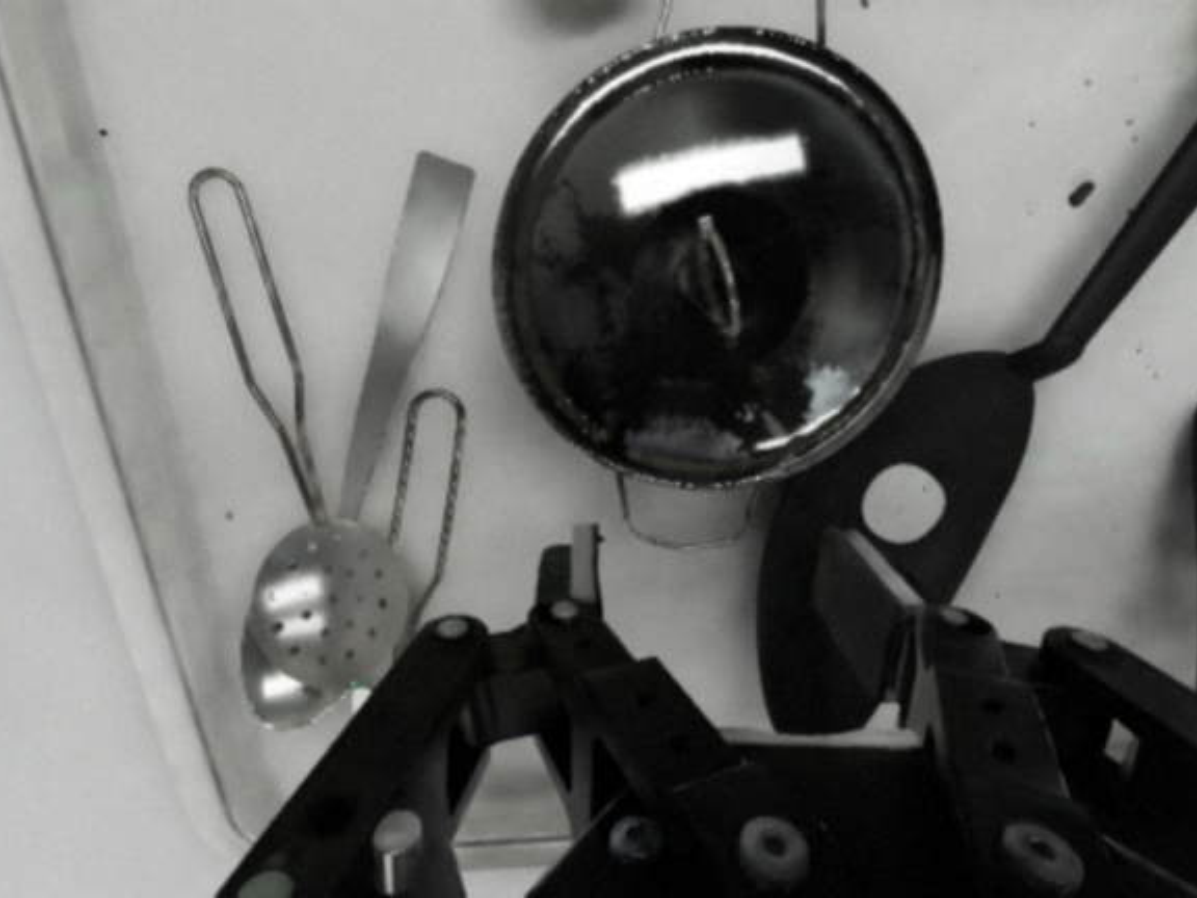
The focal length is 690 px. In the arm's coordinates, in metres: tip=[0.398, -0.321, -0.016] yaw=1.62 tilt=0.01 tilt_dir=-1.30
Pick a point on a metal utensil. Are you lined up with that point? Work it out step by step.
Metal utensil: pixel (445, 526)
Where the gripper would land: (681, 488)
Gap right in the picture ≈ -0.072 m
Gap up in the picture ≈ -0.013 m
Picture right, in the arm's axes = (cos(yaw), sin(yaw)) = (cos(1.62), sin(1.62)) = (-0.049, 0.999)
Picture up, in the arm's axes = (-sin(yaw), cos(yaw)) = (-0.999, -0.049)
Move = gap right × picture right + gap up × picture up = -0.072 × (-0.049, 0.999) + (-0.013) × (-0.999, -0.049) = (0.017, -0.071) m
Target = tip + move = (0.398, -0.321) + (0.017, -0.071) = (0.415, -0.392) m
Length of the move = √(0.017² + (-0.071)²) = 0.073 m
Lined up (within 0.02 m)? 0.073 ≥ 0.02, so no
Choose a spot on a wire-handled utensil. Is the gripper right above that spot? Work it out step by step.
Wire-handled utensil: pixel (323, 526)
Where the gripper would land: (681, 488)
Gap right in the picture ≈ -0.110 m
Gap up in the picture ≈ -0.013 m
Picture right, in the arm's axes = (cos(yaw), sin(yaw)) = (cos(1.62), sin(1.62)) = (-0.049, 0.999)
Picture up, in the arm's axes = (-sin(yaw), cos(yaw)) = (-0.999, -0.049)
Move = gap right × picture right + gap up × picture up = -0.110 × (-0.049, 0.999) + (-0.013) × (-0.999, -0.049) = (0.018, -0.109) m
Target = tip + move = (0.398, -0.321) + (0.018, -0.109) = (0.416, -0.430) m
Length of the move = √(0.018² + (-0.109)²) = 0.110 m
Lined up (within 0.02 m)? 0.110 ≥ 0.02, so no
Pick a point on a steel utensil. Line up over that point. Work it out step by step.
Steel utensil: pixel (408, 306)
Where the gripper would land: (681, 488)
Gap right in the picture ≈ -0.079 m
Gap up in the picture ≈ 0.054 m
Picture right, in the arm's axes = (cos(yaw), sin(yaw)) = (cos(1.62), sin(1.62)) = (-0.049, 0.999)
Picture up, in the arm's axes = (-sin(yaw), cos(yaw)) = (-0.999, -0.049)
Move = gap right × picture right + gap up × picture up = -0.079 × (-0.049, 0.999) + 0.054 × (-0.999, -0.049) = (-0.050, -0.082) m
Target = tip + move = (0.398, -0.321) + (-0.050, -0.082) = (0.348, -0.403) m
Length of the move = √((-0.050)² + (-0.082)²) = 0.096 m
Lined up already (within 0.02 m)? 0.096 ≥ 0.02, so no
